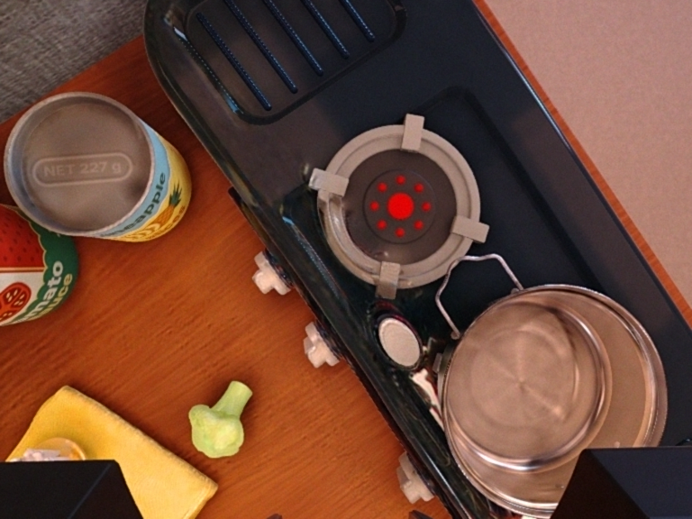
1. Camera-to-green toy broccoli @ (220, 423) range?
A. 20.9 centimeters
B. 31.8 centimeters
C. 13.7 centimeters
A
2. Camera-to-silver metal pot @ (501, 405) range?
A. 108.8 centimeters
B. 35.3 centimeters
C. 62.0 centimeters
D. 20.1 centimeters
D
3. Camera-to-spot at (669, 223) range?
A. 50.1 centimeters
B. 102.5 centimeters
B
4. Camera-to-spot at (431, 410) range?
A. 20.8 centimeters
B. 30.1 centimeters
A
5. Camera-to-spot at (84, 327) range?
A. 40.2 centimeters
B. 23.7 centimeters
B
6. Camera-to-spot at (311, 460) range?
A. 14.1 centimeters
B. 42.7 centimeters
C. 24.5 centimeters
D. 8.1 centimeters
C
7. what is distance of the spot at (522, 20) to the camera
A. 429.8 centimeters
B. 100.4 centimeters
C. 48.6 centimeters
D. 207.8 centimeters
B
